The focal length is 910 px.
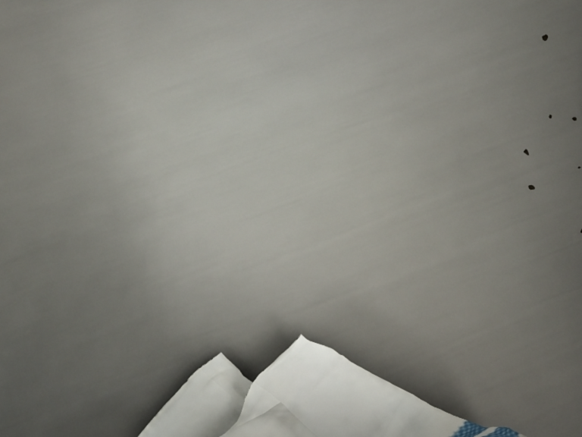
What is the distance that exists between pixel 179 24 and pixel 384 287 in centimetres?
14.7

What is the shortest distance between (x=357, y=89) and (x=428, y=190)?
5.5cm

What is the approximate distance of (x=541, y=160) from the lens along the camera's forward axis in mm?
389

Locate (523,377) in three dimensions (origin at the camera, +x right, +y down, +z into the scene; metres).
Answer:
(0.090, 0.061, 0.354)

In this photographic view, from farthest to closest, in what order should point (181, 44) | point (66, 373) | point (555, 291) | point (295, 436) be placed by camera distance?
point (181, 44) → point (555, 291) → point (66, 373) → point (295, 436)

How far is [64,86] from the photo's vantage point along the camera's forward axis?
386 mm

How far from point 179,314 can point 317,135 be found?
0.096m

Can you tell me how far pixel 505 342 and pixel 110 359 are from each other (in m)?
0.154

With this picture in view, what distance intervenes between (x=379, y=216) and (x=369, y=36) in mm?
86

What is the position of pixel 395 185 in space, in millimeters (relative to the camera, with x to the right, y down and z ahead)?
(43, -14, 380)

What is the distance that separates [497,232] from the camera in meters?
0.375

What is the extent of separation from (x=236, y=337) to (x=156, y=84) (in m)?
0.116

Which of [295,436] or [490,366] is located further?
[490,366]

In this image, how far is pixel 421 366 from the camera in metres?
0.353

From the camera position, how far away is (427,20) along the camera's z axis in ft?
1.346

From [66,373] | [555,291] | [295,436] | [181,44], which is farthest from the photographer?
[181,44]

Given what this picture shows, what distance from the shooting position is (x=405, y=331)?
1.173 ft

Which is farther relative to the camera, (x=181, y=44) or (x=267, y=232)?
(x=181, y=44)

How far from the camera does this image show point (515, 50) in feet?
1.338

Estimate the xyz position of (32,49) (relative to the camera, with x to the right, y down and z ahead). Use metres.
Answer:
(-0.112, -0.073, 0.391)

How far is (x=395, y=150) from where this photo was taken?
1.265 feet

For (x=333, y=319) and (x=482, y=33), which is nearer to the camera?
(x=333, y=319)

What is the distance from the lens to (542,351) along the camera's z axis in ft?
1.176
